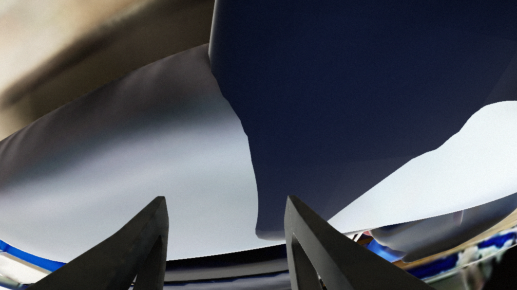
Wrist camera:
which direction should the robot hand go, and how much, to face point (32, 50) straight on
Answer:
left 17.4 cm, up 3.2 cm
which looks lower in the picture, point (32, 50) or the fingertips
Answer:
the fingertips
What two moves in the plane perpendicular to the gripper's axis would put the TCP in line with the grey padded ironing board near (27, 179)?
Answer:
left 14.8 cm, down 4.4 cm
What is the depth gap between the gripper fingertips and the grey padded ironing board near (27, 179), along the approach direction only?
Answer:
approximately 7.1 cm
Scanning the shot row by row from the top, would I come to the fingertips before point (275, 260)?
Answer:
yes
